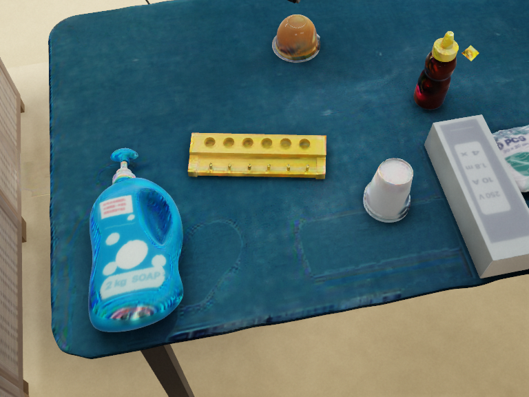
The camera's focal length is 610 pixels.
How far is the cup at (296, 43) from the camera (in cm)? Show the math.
Real size ≈ 8.3 cm
Edge pixels: (289, 61), (307, 18)
Size in the image = √((307 − 289)² + (61 − 18)²) = 47 px
Distance = focal length × real size / size in the image = 610 × 8.3 / 47 = 107.7 cm
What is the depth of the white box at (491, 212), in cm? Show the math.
Real size ≈ 25.6 cm
Edge pixels: (452, 119), (516, 271)
Size in the image = √((516 − 452)² + (271 − 119)²) = 165 px
Distance = focal length × real size / size in the image = 610 × 25.6 / 165 = 94.6 cm
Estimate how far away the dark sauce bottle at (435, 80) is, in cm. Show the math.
Real size ≈ 5.2 cm
Edge pixels: (419, 76), (449, 85)
Size in the image = √((449 − 419)² + (85 − 76)²) = 31 px
Distance = focal length × real size / size in the image = 610 × 5.2 / 31 = 102.3 cm
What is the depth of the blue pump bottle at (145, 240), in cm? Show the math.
Real size ≈ 13.3 cm
Edge pixels: (90, 240), (182, 240)
Size in the image = 182 − 90 = 92 px
Distance = focal length × real size / size in the image = 610 × 13.3 / 92 = 88.2 cm
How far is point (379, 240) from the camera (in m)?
0.938
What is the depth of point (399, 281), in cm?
90.2
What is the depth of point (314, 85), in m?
1.105
